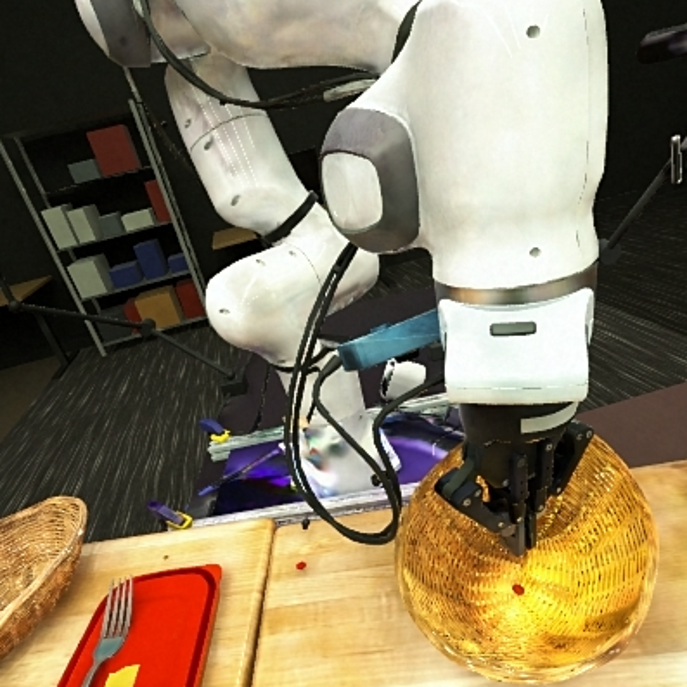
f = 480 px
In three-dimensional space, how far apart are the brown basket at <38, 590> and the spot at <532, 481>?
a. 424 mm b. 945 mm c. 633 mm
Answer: a.
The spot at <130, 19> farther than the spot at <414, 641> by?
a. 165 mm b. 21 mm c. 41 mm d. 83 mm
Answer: a.
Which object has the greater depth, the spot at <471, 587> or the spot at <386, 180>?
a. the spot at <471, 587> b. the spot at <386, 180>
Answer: a.
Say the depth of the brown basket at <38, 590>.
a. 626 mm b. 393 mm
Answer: b.
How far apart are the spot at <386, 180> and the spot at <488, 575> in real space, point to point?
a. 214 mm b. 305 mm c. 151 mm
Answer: b.
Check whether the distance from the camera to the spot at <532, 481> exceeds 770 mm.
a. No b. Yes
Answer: a.
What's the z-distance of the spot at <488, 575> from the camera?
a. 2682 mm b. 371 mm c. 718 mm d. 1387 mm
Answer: b.
